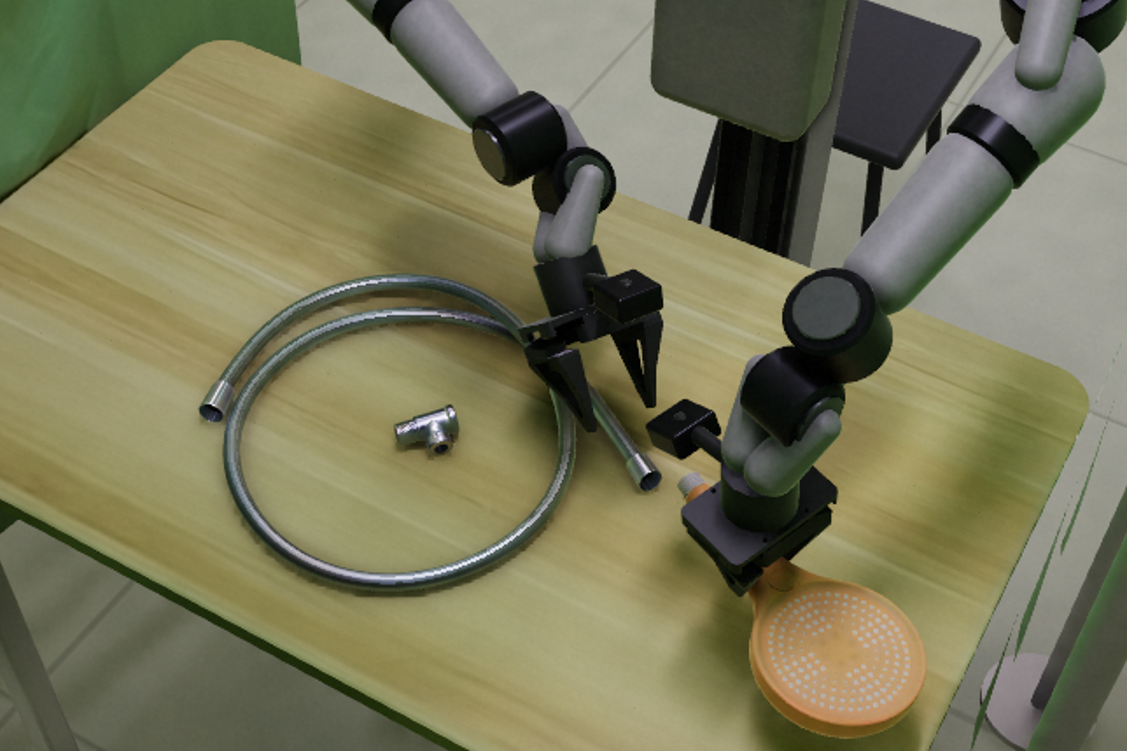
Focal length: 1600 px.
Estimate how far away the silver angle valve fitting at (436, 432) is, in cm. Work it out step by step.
Actual size ≈ 5.4 cm
Edge pixels: (399, 446), (458, 425)
Size in pixels = √((458 - 399)² + (446 - 425)²) = 63 px
Depth = focal length · actual size / size in pixels = 1600 · 5.4 / 63 = 137.1 cm
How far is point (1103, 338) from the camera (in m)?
2.557
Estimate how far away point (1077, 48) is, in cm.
106.5
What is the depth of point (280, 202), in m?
1.613
